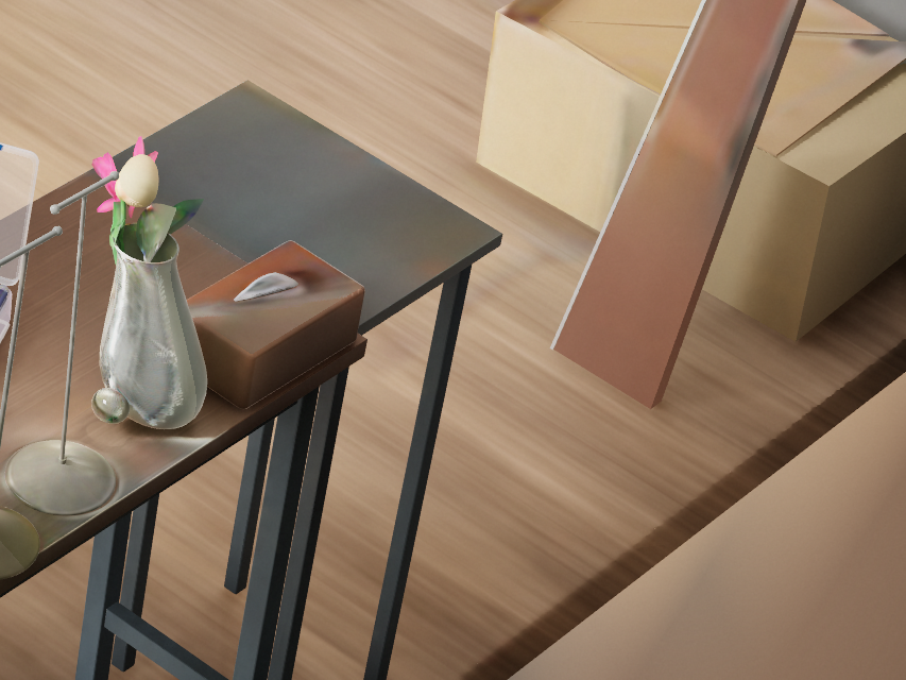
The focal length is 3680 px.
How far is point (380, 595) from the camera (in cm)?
455.5
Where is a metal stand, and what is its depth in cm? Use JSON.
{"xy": [5, 544], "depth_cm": 366.4}
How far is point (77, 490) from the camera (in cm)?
374.6
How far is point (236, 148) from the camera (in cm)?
428.3
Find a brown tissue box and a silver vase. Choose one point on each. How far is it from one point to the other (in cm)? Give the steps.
Brown tissue box: at (254, 308), depth ≈ 391.9 cm
Silver vase: at (142, 353), depth ≈ 377.8 cm
Gap across the image ≈ 12.0 cm
Depth gap = 391.9 - 377.8 = 14.1 cm
Total distance = sqrt(gap across the image^2 + depth gap^2) = sqrt(12.0^2 + 14.1^2) = 18.5 cm
